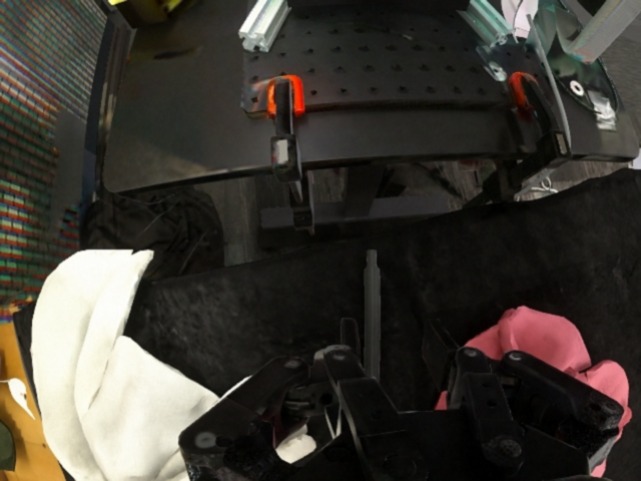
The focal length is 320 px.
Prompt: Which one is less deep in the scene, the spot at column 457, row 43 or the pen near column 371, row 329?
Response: The closer one is the pen near column 371, row 329.

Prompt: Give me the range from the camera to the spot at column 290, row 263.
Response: 216mm.

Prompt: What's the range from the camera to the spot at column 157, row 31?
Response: Its depth is about 300mm.

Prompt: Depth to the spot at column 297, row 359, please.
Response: Estimated at 115mm.

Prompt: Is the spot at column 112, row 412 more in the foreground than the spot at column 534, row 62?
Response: Yes

